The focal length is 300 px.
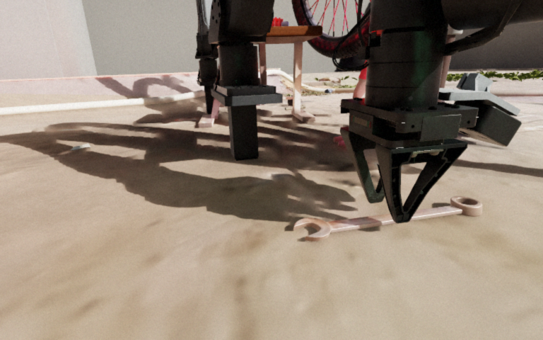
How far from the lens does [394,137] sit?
9.02 inches

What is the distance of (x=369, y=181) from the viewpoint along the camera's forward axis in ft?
0.974

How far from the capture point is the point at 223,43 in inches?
18.08

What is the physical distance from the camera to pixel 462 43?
217 mm

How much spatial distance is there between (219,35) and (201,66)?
63.2cm

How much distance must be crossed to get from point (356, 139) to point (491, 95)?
109 mm

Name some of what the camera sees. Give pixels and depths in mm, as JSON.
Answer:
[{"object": "brown stool", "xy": [282, 35], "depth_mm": 689}, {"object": "white hose", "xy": [42, 109], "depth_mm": 1125}, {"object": "large combination wrench", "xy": [370, 222], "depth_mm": 286}]

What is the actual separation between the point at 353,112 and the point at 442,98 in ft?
0.228

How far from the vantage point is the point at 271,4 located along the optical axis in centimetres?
43.1

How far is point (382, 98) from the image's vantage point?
0.778 ft

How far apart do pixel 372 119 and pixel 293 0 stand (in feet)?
3.105

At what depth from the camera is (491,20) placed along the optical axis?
0.180 m

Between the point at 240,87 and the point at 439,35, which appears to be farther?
the point at 240,87

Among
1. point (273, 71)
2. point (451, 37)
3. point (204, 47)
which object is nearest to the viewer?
point (451, 37)

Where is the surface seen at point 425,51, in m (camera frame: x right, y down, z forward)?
(0.111, -0.085, 0.217)

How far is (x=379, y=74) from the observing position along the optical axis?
23.5cm

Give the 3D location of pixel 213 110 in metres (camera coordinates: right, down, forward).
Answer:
(-0.170, -0.172, 0.879)

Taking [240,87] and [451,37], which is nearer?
[240,87]
